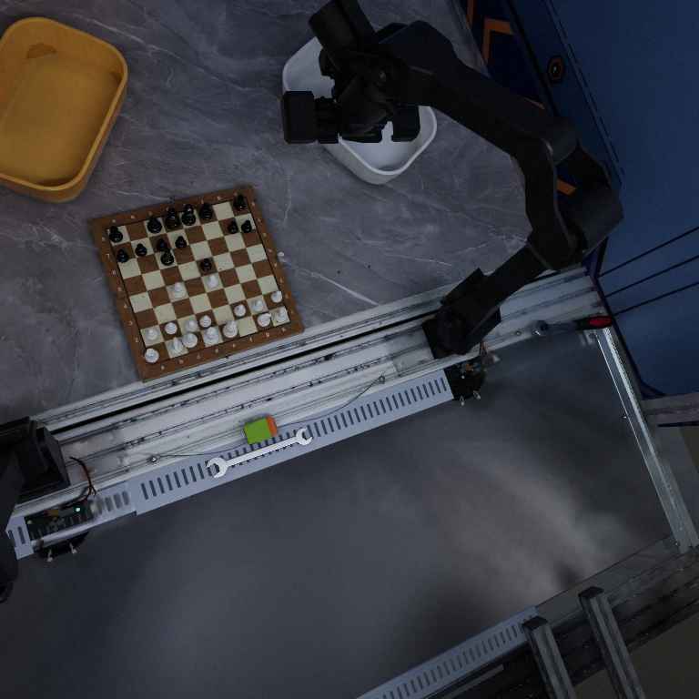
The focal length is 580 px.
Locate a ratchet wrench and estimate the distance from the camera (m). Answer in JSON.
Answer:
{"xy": [538, 331], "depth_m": 0.964}

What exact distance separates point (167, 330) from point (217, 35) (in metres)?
0.50

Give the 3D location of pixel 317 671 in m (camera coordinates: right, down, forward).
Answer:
(-0.044, 0.441, 0.791)

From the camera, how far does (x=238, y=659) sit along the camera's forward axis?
76.9 centimetres

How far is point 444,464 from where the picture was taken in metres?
0.90

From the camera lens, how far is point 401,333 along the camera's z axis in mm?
932

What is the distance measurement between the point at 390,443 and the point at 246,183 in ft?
1.51

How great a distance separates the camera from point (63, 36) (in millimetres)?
822

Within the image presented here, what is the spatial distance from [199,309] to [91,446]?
0.23 meters

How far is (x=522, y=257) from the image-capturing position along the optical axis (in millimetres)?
642

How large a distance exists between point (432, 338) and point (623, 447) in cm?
39.4

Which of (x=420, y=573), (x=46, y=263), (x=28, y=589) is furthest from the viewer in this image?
(x=420, y=573)

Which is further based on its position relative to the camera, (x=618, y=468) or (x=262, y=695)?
(x=618, y=468)

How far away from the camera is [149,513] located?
77.6 cm

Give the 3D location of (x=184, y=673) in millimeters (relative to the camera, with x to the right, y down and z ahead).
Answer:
(-214, 419, 749)

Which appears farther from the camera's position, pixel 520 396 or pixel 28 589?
pixel 520 396

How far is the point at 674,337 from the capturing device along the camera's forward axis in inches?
35.77

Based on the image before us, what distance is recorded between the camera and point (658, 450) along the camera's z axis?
1000mm
